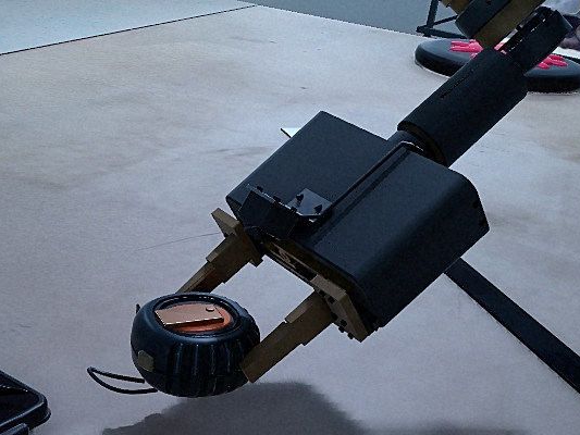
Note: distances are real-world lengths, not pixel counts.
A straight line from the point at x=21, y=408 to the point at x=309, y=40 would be 50 in long.
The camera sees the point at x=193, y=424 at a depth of 21 in.
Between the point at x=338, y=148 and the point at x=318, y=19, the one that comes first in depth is the point at x=338, y=148.
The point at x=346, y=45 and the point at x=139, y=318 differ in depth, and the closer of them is the point at x=139, y=318.
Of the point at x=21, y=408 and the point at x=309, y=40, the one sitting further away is the point at x=309, y=40.
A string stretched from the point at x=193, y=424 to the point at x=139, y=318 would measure 3 in.
